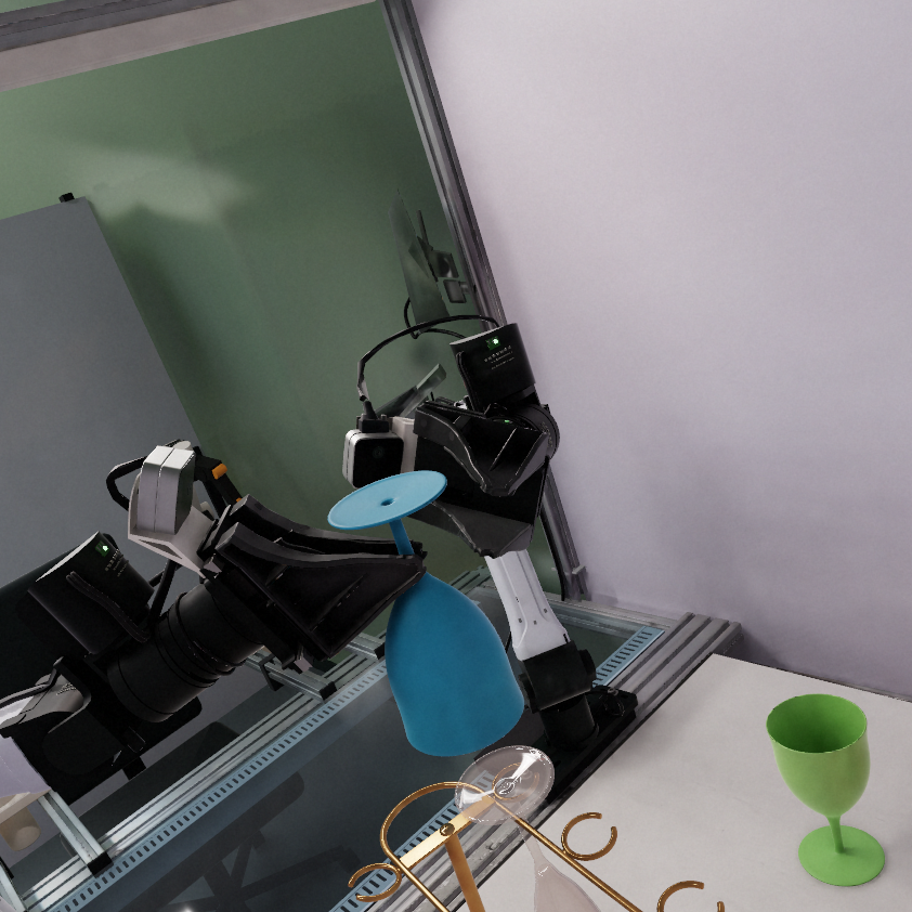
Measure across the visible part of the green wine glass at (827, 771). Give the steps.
True span ≈ 18.5 cm
Edges: (808, 694), (857, 885)
Apparent span = sqrt((857 - 808)^2 + (885 - 694)^2) = 197 px
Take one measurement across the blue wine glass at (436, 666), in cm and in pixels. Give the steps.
True span ≈ 7.7 cm
Edges: (390, 685), (501, 641)
Apparent span = sqrt((501 - 390)^2 + (685 - 641)^2) = 119 px
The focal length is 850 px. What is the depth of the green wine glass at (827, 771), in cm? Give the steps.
Distance = focal length * true span / apparent span = 850 * 18.5 / 197 = 79.8 cm
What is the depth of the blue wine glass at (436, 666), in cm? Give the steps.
Distance = focal length * true span / apparent span = 850 * 7.7 / 119 = 55.0 cm
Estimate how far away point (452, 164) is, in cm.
118.3
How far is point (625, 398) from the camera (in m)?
1.172
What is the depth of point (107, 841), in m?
1.283
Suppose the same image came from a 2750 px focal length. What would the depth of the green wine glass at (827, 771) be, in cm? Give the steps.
Distance = focal length * true span / apparent span = 2750 * 18.5 / 197 = 258.2 cm
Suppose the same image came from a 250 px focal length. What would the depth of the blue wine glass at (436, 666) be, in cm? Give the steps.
Distance = focal length * true span / apparent span = 250 * 7.7 / 119 = 16.2 cm
